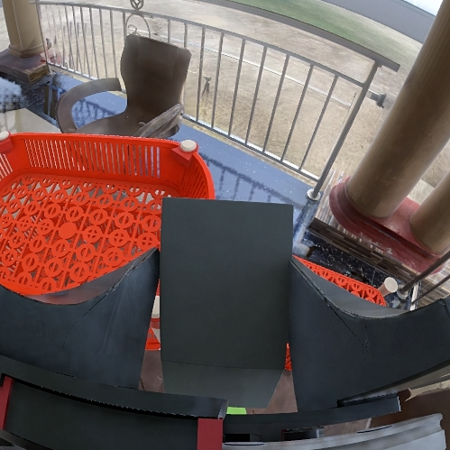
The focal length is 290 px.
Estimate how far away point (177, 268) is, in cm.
13.1
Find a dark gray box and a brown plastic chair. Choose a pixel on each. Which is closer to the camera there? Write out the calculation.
Dark gray box: at (235, 364), depth ≈ 12.2 cm
Brown plastic chair: at (151, 84), depth ≈ 117.7 cm
Depths: 12.2 < 117.7
Closer: dark gray box
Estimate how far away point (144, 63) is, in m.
1.11
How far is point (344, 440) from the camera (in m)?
0.03
